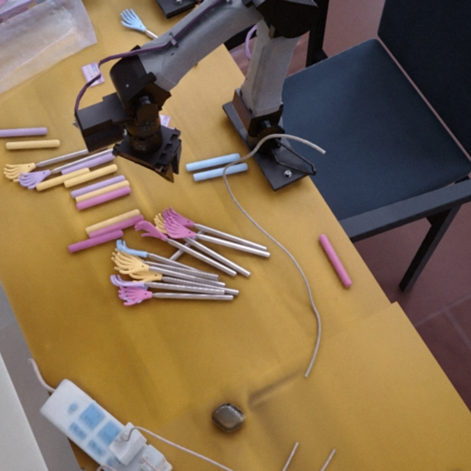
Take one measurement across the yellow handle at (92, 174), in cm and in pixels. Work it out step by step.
Actual span ≈ 10.3 cm
Edge pixels: (64, 184), (116, 167)
Span in the image = √((116 − 64)² + (184 − 167)²) = 55 px
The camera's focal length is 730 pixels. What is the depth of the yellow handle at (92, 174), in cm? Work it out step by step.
Depth = focal length × actual span / span in the image = 730 × 10.3 / 55 = 136.7 cm
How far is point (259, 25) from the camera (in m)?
1.10
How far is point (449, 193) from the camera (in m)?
1.47
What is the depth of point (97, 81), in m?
1.48
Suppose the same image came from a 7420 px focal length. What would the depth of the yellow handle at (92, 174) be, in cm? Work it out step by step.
Depth = focal length × actual span / span in the image = 7420 × 10.3 / 55 = 1389.6 cm
